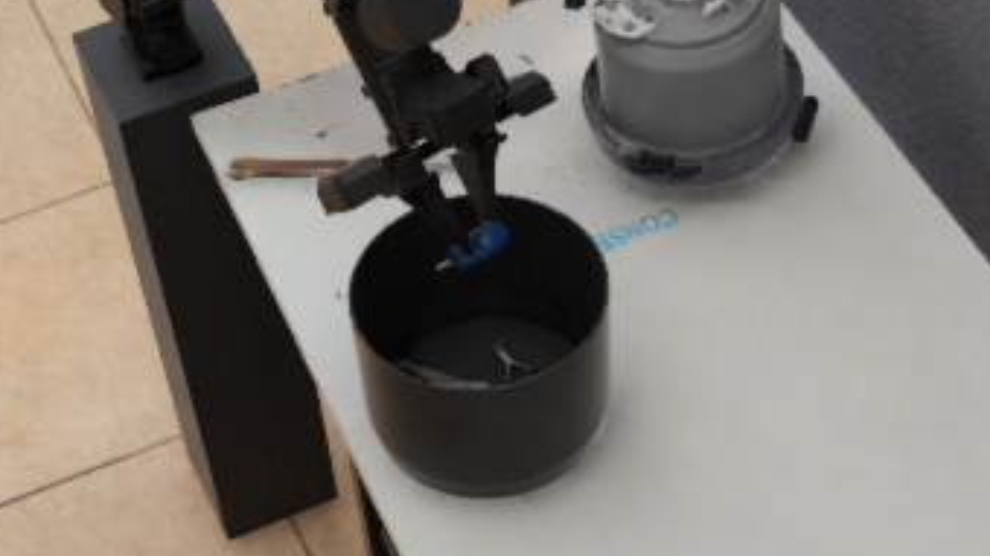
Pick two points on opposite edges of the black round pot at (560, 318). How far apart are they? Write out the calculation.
True span ≈ 19.9 cm
Edges: (358, 369), (610, 327)
Span in pixels = √((610 − 358)² + (369 − 327)²) = 255 px
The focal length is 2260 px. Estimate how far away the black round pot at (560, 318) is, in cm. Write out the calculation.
Distance = focal length × true span / span in pixels = 2260 × 19.9 / 255 = 176.4 cm
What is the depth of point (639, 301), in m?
1.937
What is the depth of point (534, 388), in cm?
170.8
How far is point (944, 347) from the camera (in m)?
1.886
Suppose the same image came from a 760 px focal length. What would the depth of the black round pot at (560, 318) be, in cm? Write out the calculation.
Distance = focal length × true span / span in pixels = 760 × 19.9 / 255 = 59.3 cm
